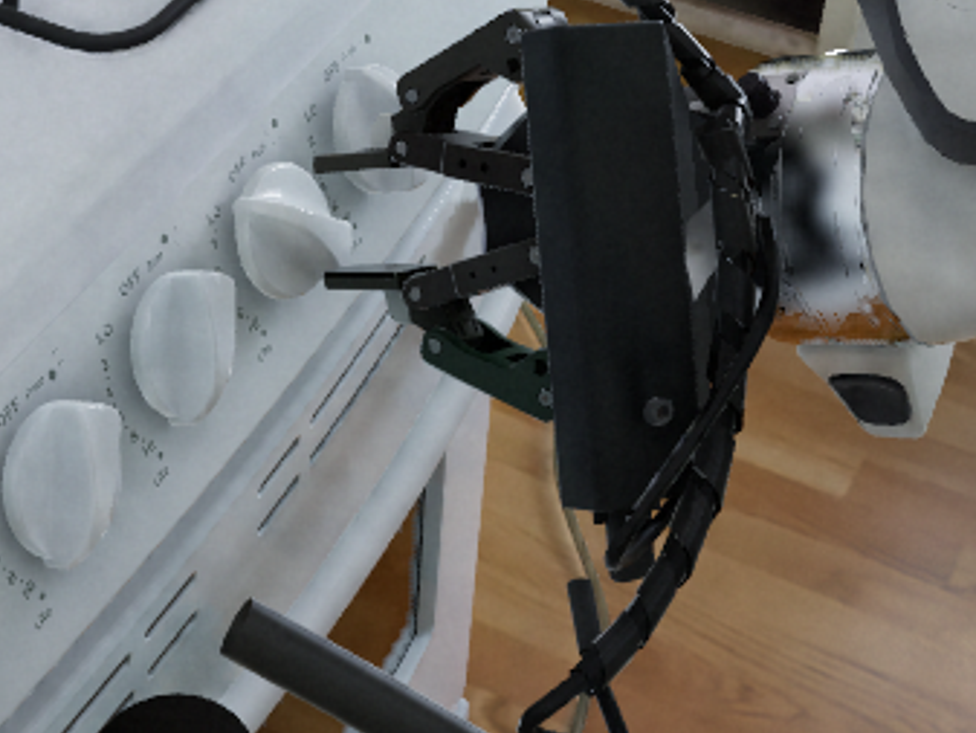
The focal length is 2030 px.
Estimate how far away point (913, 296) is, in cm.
56.0
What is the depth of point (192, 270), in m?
0.723
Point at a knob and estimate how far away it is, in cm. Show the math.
Pixel: (68, 447)
Edge pixels: (62, 399), (62, 567)
Apparent size = 567 - 399 = 168 px
True size ~ 5.3 cm
Distance = focal length * true size / apparent size = 2030 * 5.3 / 168 = 64.0 cm
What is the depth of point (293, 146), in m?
0.772
